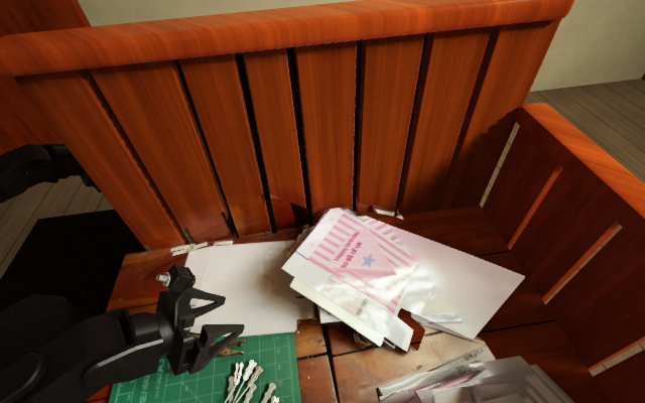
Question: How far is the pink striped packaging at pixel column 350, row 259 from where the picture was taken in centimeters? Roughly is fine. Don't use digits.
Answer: sixty-two centimetres

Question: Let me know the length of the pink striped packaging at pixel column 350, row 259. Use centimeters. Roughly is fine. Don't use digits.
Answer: thirty-six centimetres

